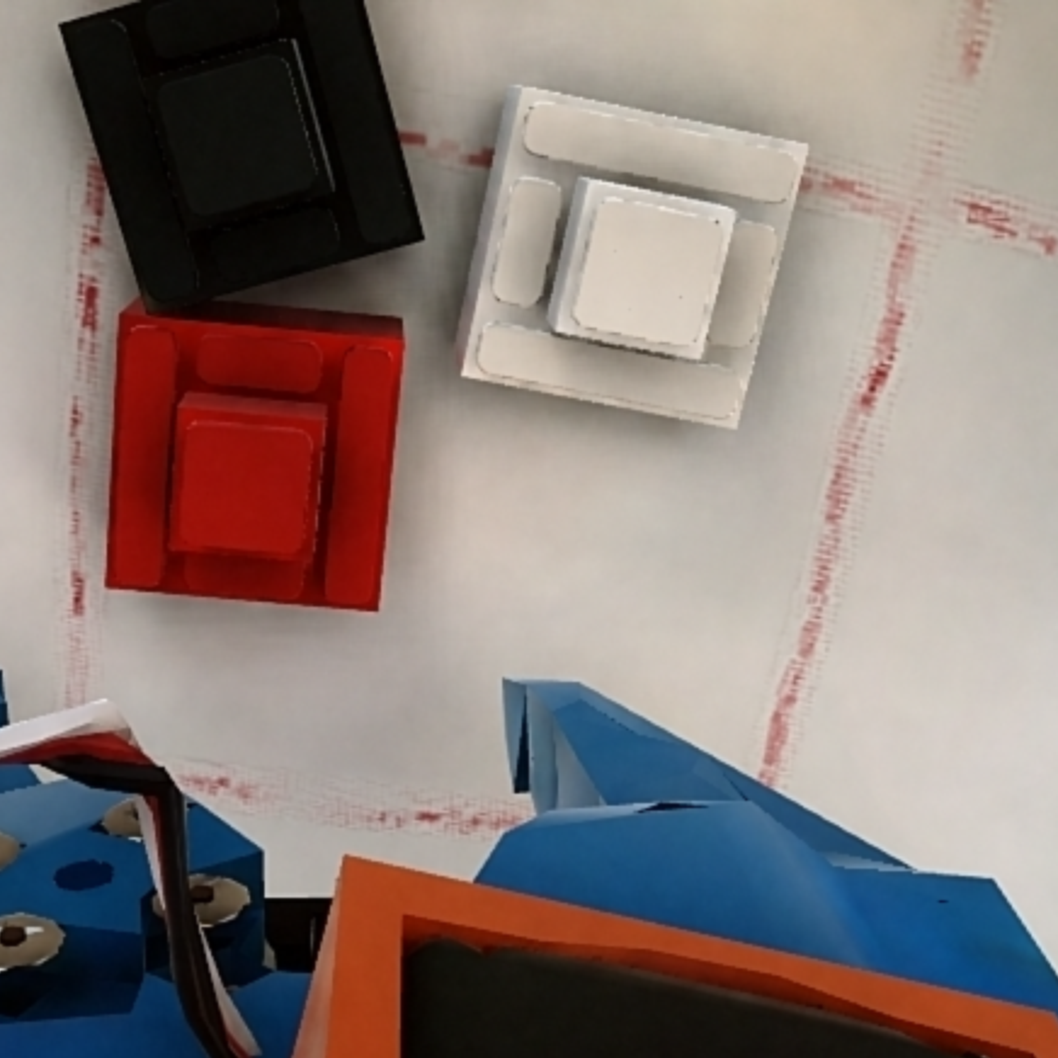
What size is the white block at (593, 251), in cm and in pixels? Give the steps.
Actual span ≈ 3.3 cm
Edge pixels: (478, 228), (771, 288)
Span in the image = √((771 − 478)² + (288 − 228)²) = 299 px
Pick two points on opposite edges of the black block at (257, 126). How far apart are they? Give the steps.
Actual span ≈ 3.2 cm
Edge pixels: (102, 169), (388, 91)
Span in the image = √((388 − 102)² + (169 − 91)²) = 296 px
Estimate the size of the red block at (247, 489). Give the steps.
Actual span ≈ 3.5 cm
Edge pixels: (238, 599), (264, 303)
Span in the image = √((264 − 238)² + (599 − 303)²) = 297 px
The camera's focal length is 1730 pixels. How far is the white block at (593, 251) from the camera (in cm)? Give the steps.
Distance from the camera = focal length × actual span ÷ span in the image = 1730 × 3.3 ÷ 299 = 19.1 cm
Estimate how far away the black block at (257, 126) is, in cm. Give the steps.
Distance from the camera = focal length × actual span ÷ span in the image = 1730 × 3.2 ÷ 296 = 18.7 cm
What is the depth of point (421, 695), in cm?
22.4
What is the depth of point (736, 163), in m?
0.185
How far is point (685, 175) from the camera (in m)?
0.185
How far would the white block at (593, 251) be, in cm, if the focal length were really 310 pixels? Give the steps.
Distance from the camera = focal length × actual span ÷ span in the image = 310 × 3.3 ÷ 299 = 3.4 cm
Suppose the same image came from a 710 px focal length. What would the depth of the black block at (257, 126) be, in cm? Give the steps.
Distance from the camera = focal length × actual span ÷ span in the image = 710 × 3.2 ÷ 296 = 7.7 cm
